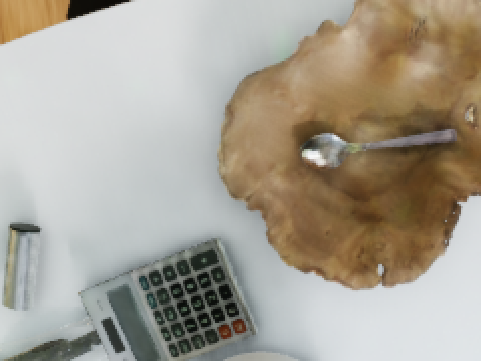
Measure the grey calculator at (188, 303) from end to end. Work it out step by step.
True size ≈ 14.3 cm
Edges: (99, 339), (239, 284)
Apparent size = √((239 - 99)² + (339 - 284)²) = 150 px
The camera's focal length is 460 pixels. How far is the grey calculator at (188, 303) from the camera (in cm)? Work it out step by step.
Depth = focal length · true size / apparent size = 460 · 14.3 / 150 = 43.9 cm
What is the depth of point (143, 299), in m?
0.419
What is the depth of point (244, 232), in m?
0.430
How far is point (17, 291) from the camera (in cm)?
40.4
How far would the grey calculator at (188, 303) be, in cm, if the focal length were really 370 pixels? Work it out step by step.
Depth = focal length · true size / apparent size = 370 · 14.3 / 150 = 35.3 cm
